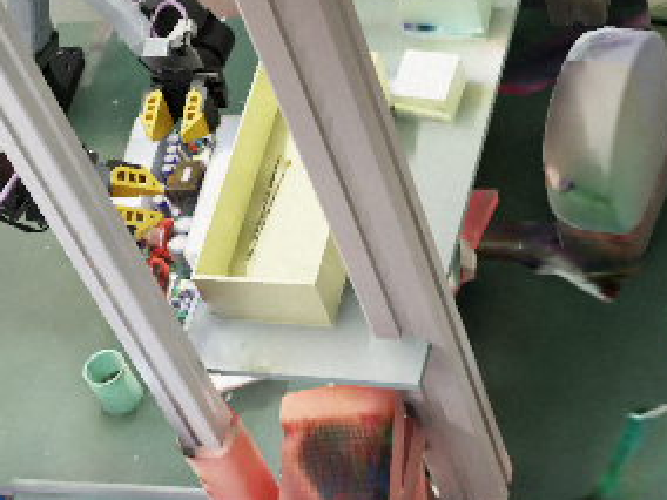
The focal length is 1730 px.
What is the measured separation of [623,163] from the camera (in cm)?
207.7

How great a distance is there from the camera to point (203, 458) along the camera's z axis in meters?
1.866

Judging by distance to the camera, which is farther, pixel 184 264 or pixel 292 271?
pixel 184 264

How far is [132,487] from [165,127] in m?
0.460

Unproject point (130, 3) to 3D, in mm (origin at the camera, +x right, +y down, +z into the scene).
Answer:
(-268, -326, 2287)

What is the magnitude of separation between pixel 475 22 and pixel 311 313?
41.8cm

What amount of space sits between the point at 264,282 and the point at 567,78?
0.514m

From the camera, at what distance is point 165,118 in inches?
86.95

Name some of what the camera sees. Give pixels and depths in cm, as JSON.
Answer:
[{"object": "small green cup", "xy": [106, 362], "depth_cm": 225.7}, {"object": "grey post", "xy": [355, 116], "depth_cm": 150.7}]

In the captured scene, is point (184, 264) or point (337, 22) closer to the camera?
point (337, 22)

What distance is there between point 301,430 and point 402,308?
0.195m

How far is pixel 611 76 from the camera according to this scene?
80.86 inches

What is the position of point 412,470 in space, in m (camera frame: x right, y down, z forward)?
(0.085, 0.238, 1.867)

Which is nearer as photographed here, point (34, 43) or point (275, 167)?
point (275, 167)

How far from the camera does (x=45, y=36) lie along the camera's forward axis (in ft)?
8.208

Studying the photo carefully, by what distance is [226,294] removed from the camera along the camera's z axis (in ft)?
5.938

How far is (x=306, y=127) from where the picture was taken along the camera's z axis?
1.532 meters

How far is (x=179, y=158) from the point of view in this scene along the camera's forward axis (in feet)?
7.965
